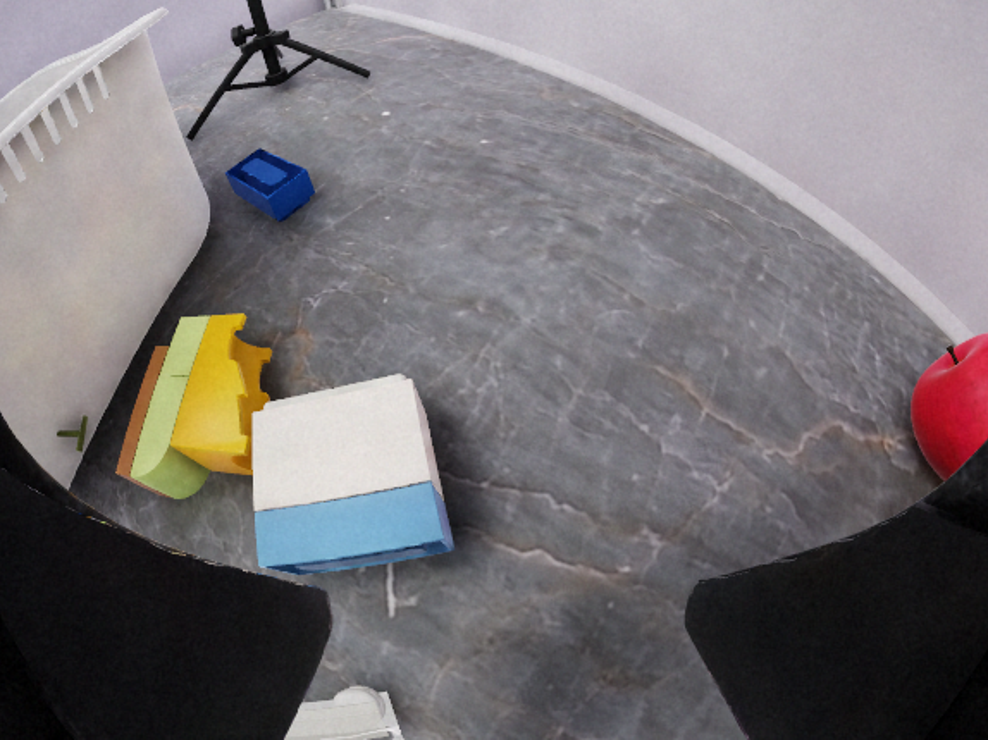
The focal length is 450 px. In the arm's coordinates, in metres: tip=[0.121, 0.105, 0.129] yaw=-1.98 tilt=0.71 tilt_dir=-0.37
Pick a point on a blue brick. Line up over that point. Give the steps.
Blue brick: at (293, 185)
Where the gripper would land: (510, 591)
Gap right in the picture: about -0.127 m
Gap up in the picture: about 0.211 m
Picture right, in the arm's axes = (cos(yaw), sin(yaw)) = (cos(-1.98), sin(-1.98)) = (-0.398, -0.917)
Picture up, in the arm's axes = (-sin(yaw), cos(yaw)) = (0.917, -0.398)
Move = gap right * picture right + gap up * picture up = -0.127 * (-0.398, -0.917) + 0.211 * (0.917, -0.398) = (0.244, 0.032) m
Goal = tip + move = (0.121, 0.105) + (0.244, 0.032) = (0.365, 0.137) m
Length of the move = sqrt(0.244^2 + 0.032^2) = 0.246 m
Lined up before moving (within 0.02 m)? 0.246 >= 0.02, so no
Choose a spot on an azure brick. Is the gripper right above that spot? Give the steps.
Azure brick: at (377, 532)
Where the gripper would land: (510, 591)
Gap right in the picture: about -0.041 m
Gap up in the picture: about 0.016 m
Picture right, in the arm's axes = (cos(yaw), sin(yaw)) = (cos(-1.98), sin(-1.98)) = (-0.398, -0.917)
Picture up, in the arm's axes = (-sin(yaw), cos(yaw)) = (0.917, -0.398)
Move = gap right * picture right + gap up * picture up = -0.041 * (-0.398, -0.917) + 0.016 * (0.917, -0.398) = (0.031, 0.031) m
Goal = tip + move = (0.121, 0.105) + (0.031, 0.031) = (0.152, 0.136) m
Length of the move = sqrt(0.031^2 + 0.031^2) = 0.044 m
Lined up (within 0.02 m)? 0.044 >= 0.02, so no
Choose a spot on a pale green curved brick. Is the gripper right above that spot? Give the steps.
Pale green curved brick: at (167, 462)
Where the gripper would land: (510, 591)
Gap right in the picture: about -0.136 m
Gap up in the picture: about 0.034 m
Picture right, in the arm's axes = (cos(yaw), sin(yaw)) = (cos(-1.98), sin(-1.98)) = (-0.398, -0.917)
Picture up, in the arm's axes = (-sin(yaw), cos(yaw)) = (0.917, -0.398)
Move = gap right * picture right + gap up * picture up = -0.136 * (-0.398, -0.917) + 0.034 * (0.917, -0.398) = (0.085, 0.111) m
Goal = tip + move = (0.121, 0.105) + (0.085, 0.111) = (0.206, 0.216) m
Length of the move = sqrt(0.085^2 + 0.111^2) = 0.140 m
Lined up (within 0.02 m)? 0.140 >= 0.02, so no
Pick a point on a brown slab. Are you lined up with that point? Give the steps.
Brown slab: at (128, 463)
Where the gripper would land: (510, 591)
Gap right in the picture: about -0.155 m
Gap up in the picture: about 0.029 m
Picture right, in the arm's axes = (cos(yaw), sin(yaw)) = (cos(-1.98), sin(-1.98)) = (-0.398, -0.917)
Picture up, in the arm's axes = (-sin(yaw), cos(yaw)) = (0.917, -0.398)
Move = gap right * picture right + gap up * picture up = -0.155 * (-0.398, -0.917) + 0.029 * (0.917, -0.398) = (0.088, 0.131) m
Goal = tip + move = (0.121, 0.105) + (0.088, 0.131) = (0.209, 0.236) m
Length of the move = sqrt(0.088^2 + 0.131^2) = 0.158 m
Lined up (within 0.02 m)? 0.158 >= 0.02, so no
